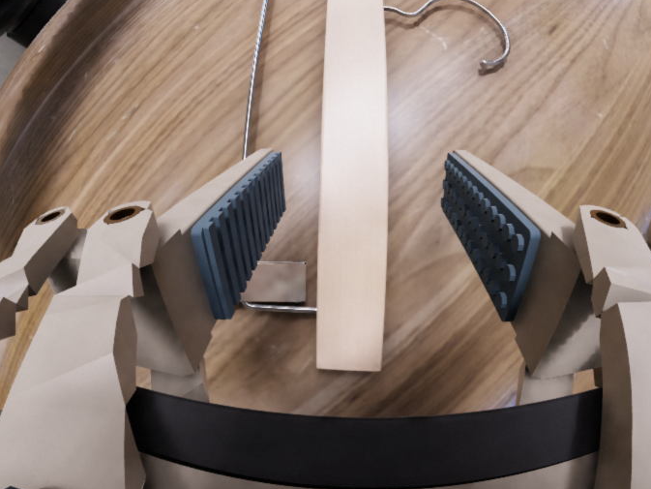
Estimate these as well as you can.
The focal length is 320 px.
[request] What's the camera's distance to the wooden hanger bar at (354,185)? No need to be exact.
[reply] Approximately 5 inches.
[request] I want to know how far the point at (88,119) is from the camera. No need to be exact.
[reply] Approximately 6 inches.
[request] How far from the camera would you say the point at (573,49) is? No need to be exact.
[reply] Approximately 5 inches.
